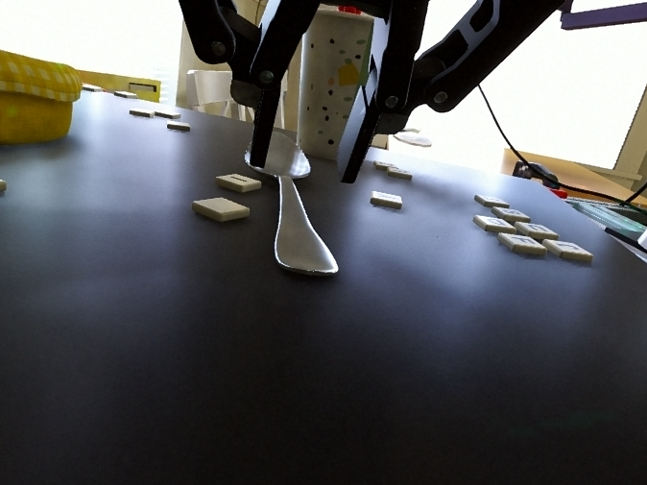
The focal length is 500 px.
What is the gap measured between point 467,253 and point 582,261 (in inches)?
2.75

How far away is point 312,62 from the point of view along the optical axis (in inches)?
15.66

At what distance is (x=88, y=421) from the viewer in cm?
9.4

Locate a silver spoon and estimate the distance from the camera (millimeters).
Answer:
(306,254), 191 millimeters

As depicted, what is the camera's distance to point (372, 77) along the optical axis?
198mm

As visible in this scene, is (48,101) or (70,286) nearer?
(70,286)

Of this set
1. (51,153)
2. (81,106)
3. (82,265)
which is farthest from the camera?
(81,106)

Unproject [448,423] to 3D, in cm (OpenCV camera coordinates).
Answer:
(2.9, 4.1, 11.4)

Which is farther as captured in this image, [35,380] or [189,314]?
[189,314]

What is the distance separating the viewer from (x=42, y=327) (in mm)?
119

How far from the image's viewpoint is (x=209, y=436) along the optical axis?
9.6cm

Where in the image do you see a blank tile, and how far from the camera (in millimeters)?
[223, 209], 218 millimeters

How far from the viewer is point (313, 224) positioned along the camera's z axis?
23.9 centimetres

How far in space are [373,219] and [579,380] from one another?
142mm

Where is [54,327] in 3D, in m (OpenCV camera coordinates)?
(-0.066, 0.021, 0.120)

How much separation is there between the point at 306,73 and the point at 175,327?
1.049ft

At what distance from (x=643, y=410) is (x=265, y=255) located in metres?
0.128

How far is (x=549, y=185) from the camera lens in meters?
0.683

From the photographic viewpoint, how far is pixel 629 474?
0.356 ft
